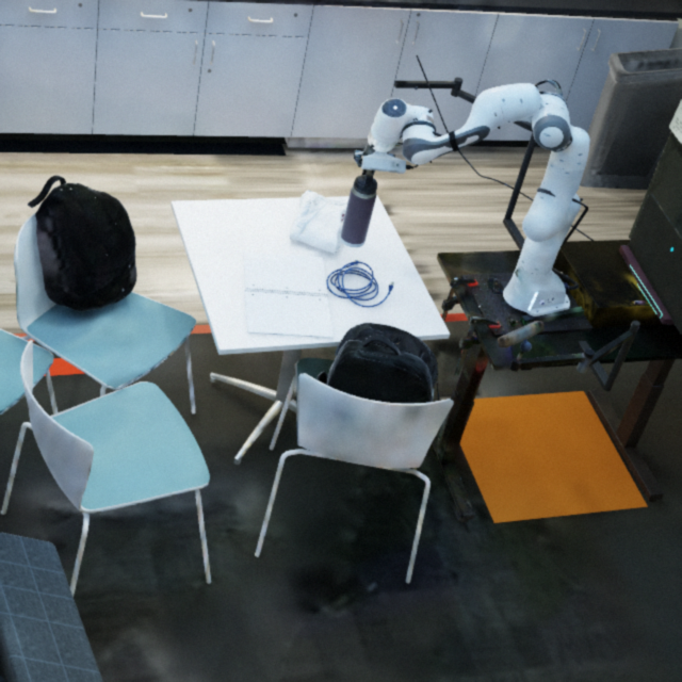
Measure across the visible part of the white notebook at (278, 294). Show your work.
True size ~ 27.3 cm
Edges: (245, 294), (327, 294)
Size in the image = 327 - 245 = 82 px
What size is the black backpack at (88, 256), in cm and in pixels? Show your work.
True size ~ 43.0 cm
Edges: (74, 183), (99, 308)
Size in the image = sqrt((99 - 74)**2 + (308 - 183)**2) = 127 px
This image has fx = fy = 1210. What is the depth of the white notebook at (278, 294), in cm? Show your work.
Depth = focal length * true size / size in the image = 1210 * 27.3 / 82 = 402.8 cm
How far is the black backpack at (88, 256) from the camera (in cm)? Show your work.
Depth = focal length * true size / size in the image = 1210 * 43.0 / 127 = 409.7 cm
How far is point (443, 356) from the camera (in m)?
4.93
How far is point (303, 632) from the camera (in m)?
3.81
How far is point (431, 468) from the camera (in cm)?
444.6
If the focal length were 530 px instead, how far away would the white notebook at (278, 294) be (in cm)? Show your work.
Depth = focal length * true size / size in the image = 530 * 27.3 / 82 = 176.5 cm
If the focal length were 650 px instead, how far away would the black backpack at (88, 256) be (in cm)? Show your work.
Depth = focal length * true size / size in the image = 650 * 43.0 / 127 = 220.1 cm
